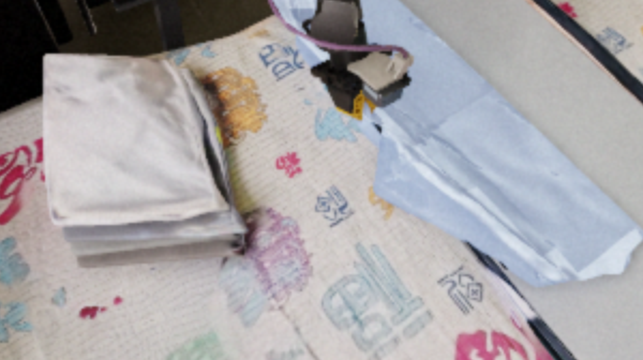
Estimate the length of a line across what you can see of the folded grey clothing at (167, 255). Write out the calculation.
Actual size ≈ 24.2 cm
Edges: (79, 267), (244, 245)
Apparent size = √((244 - 79)² + (267 - 245)²) = 166 px
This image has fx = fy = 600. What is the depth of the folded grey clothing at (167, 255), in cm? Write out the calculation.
Depth = focal length · actual size / apparent size = 600 · 24.2 / 166 = 87.5 cm
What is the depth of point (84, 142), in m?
0.874
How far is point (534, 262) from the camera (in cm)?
82.5
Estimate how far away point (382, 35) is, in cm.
107.6
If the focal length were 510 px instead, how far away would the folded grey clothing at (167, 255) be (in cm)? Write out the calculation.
Depth = focal length · actual size / apparent size = 510 · 24.2 / 166 = 74.3 cm
